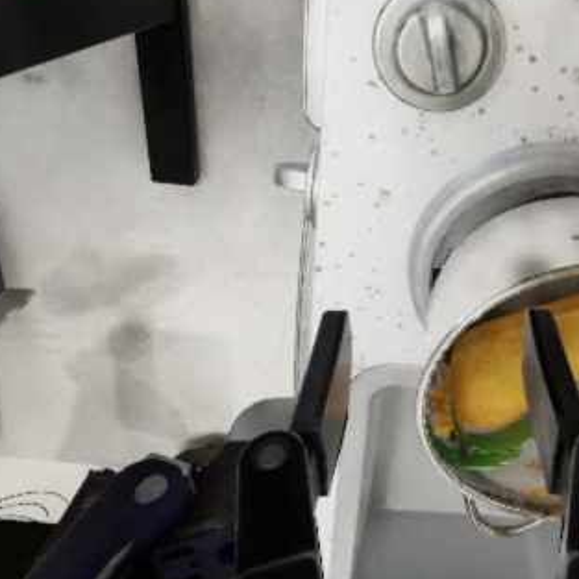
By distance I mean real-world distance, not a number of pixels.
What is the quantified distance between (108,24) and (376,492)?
53.9 centimetres

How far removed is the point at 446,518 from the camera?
1.537 ft

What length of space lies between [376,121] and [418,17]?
0.050 m

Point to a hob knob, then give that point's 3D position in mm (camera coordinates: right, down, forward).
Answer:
[426,41], at (52, -94, 173)

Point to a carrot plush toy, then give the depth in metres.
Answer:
(478, 393), 0.207 metres

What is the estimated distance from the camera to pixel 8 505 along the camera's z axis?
1566mm

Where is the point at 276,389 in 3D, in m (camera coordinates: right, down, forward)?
(0.007, 0.184, 1.175)

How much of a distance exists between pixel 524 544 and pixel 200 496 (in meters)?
0.438

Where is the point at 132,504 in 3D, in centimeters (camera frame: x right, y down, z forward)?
(-2.1, 3.2, 10.2)

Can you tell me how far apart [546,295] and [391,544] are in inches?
12.34

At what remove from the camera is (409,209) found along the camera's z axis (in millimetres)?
231

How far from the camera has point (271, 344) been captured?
43.42 inches

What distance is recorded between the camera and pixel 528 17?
0.167 m

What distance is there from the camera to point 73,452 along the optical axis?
4.626 feet

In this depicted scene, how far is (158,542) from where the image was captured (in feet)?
0.327

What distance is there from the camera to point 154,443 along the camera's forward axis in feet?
4.413
